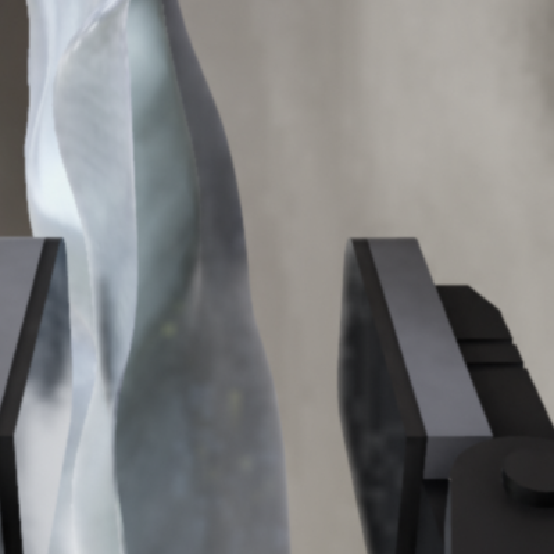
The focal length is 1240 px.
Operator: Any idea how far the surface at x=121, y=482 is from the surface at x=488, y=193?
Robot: about 10.1 cm
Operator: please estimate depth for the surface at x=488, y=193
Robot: about 19.1 cm
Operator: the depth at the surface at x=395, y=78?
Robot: about 20.7 cm
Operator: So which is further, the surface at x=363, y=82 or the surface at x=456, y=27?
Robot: the surface at x=363, y=82
